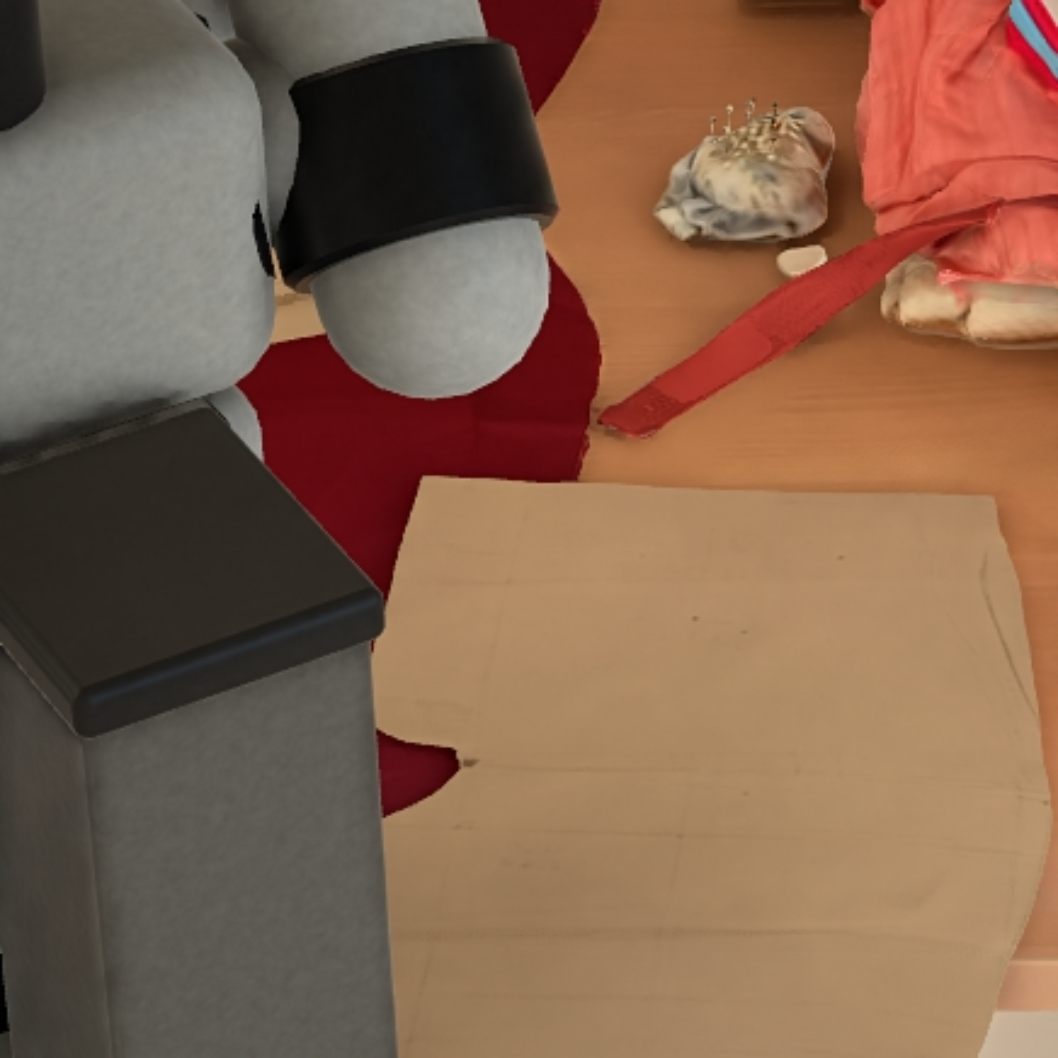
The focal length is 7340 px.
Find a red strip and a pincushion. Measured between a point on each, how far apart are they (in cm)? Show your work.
Red strip: pixel (707, 370), depth ≈ 310.0 cm
Pincushion: pixel (782, 163), depth ≈ 317.4 cm
Offset in the image plane ≈ 9.6 cm
Depth offset = 317.4 - 310.0 = 7.4 cm
Total distance = sqrt(offset in the image plane^2 + depth offset^2) = sqrt(9.6^2 + 7.4^2) = 12.1 cm
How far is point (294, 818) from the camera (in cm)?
237.1
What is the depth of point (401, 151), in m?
2.421
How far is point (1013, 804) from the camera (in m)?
2.858
